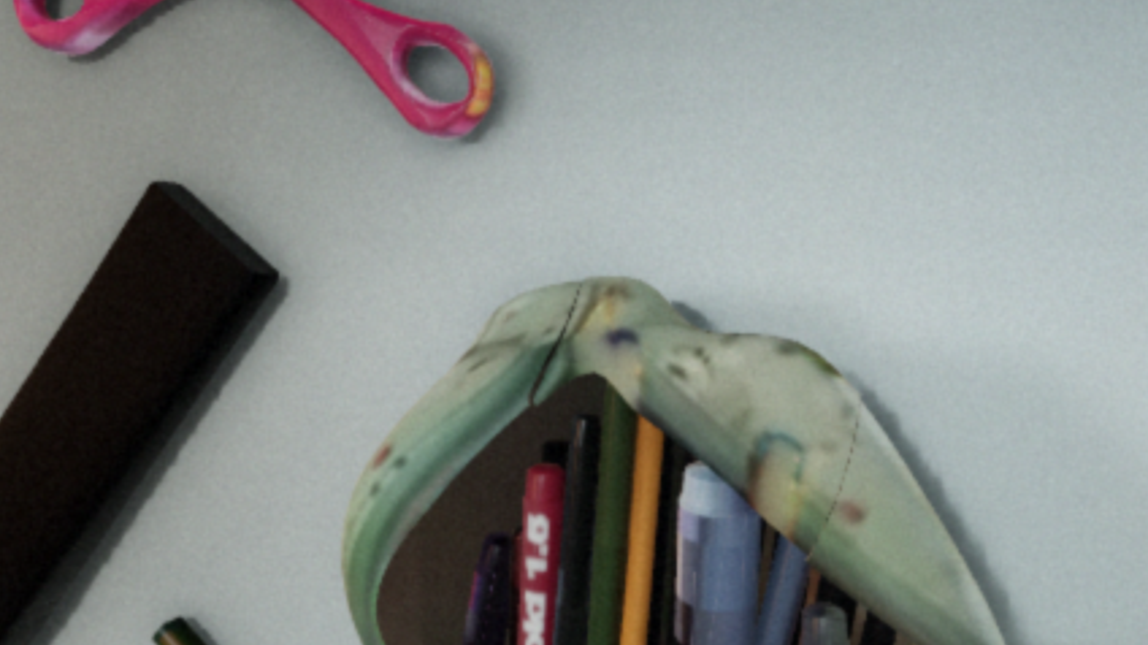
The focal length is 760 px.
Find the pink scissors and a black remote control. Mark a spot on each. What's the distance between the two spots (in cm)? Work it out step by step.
Pink scissors: at (366, 31), depth ≈ 20.4 cm
Black remote control: at (163, 266), depth ≈ 22.1 cm
Difference across the image ≈ 8.9 cm
Depth difference = 22.1 − 20.4 = 1.7 cm
Total distance = √(difference across the image² + depth difference²) = √(8.9² + 1.7²) = 9.1 cm
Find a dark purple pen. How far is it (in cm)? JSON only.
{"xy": [488, 640], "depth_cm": 19.8}
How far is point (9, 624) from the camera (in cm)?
24.3
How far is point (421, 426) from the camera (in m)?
0.16
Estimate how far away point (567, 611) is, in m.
0.18
